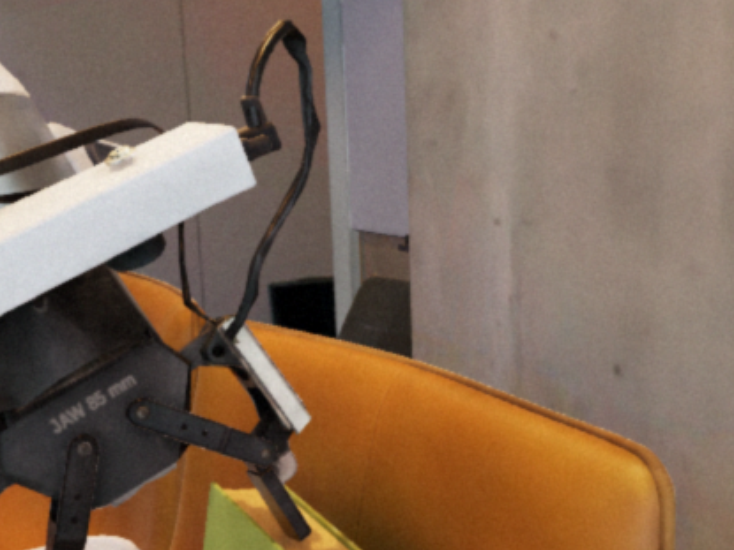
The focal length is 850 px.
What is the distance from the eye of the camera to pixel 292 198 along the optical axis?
0.343 metres

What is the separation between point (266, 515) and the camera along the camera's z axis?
0.411 metres

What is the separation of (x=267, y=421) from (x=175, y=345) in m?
0.287

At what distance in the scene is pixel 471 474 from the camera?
375mm

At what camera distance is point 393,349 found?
1630mm

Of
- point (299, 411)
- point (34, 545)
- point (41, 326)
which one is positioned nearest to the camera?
point (41, 326)

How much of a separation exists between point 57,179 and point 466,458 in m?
0.207

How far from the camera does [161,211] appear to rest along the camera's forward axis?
0.277 metres

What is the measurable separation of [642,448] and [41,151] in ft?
0.787

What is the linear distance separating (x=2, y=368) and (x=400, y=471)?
190mm

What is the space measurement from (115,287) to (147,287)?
1.457 feet

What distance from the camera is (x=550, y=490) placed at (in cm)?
33.2

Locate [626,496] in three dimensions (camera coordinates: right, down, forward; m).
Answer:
(0.096, 0.082, 0.306)

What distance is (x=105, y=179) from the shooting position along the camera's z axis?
0.276m

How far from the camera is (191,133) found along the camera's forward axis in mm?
295

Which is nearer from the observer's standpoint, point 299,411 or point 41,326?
point 41,326

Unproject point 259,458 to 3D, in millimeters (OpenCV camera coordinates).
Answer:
(-47, 80, 368)

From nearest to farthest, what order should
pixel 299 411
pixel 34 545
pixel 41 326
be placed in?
1. pixel 41 326
2. pixel 299 411
3. pixel 34 545

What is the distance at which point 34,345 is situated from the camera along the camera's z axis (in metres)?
0.315

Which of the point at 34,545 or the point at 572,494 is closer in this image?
the point at 572,494

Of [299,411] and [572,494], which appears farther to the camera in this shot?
[299,411]

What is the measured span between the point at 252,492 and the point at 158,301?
0.323m

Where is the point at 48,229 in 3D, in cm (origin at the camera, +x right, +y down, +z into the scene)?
(-9.4, -1.3, 25.8)
